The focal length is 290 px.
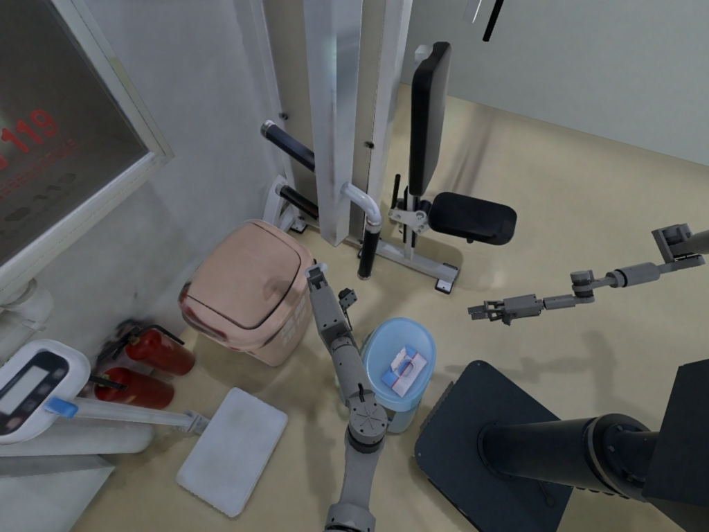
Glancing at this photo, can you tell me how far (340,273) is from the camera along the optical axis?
1.823 metres

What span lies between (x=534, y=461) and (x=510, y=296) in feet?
3.605

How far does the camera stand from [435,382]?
4.970ft

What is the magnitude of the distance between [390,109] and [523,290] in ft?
4.501

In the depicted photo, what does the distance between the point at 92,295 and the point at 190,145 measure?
0.665 metres

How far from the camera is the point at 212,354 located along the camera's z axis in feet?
5.066

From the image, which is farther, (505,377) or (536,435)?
(505,377)

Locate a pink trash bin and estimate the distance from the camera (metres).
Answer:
(237, 298), 1.032 metres

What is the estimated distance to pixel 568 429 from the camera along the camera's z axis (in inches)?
29.20

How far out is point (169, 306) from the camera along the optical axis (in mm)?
1429

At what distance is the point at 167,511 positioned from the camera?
1215 millimetres

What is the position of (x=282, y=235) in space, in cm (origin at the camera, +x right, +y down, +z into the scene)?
(-28.9, -12.4, 118.8)

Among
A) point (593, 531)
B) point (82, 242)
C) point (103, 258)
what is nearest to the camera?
point (82, 242)

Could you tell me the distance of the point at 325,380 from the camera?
1499 millimetres

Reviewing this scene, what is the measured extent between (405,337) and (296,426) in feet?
2.301

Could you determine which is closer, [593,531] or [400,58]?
[400,58]

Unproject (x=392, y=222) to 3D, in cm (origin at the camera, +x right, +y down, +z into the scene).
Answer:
(26.2, -30.0, 204.5)

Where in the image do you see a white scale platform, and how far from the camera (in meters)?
(246,421), 1.308 meters

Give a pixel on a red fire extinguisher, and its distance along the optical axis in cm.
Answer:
(147, 346), 118.2 cm

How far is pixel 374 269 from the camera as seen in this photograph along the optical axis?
6.063 feet
